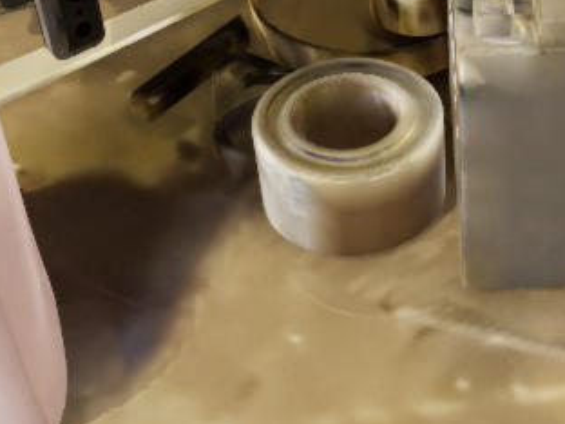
> How far does the spot at pixel (553, 116) lie from the point of view of this shot?
0.364 metres
> Tell me how far it is between the spot at pixel (359, 95) and the spot at pixel (261, 167).
0.044 metres
> closer to camera: the spot at pixel (359, 95) or the spot at pixel (2, 258)?
the spot at pixel (2, 258)
> For the spot at pixel (509, 77) and the spot at pixel (261, 167), whose distance to the camera is larger?
the spot at pixel (261, 167)
> What's the spatial distance between the spot at pixel (553, 116) and the spot at pixel (2, 258)?
0.154 metres
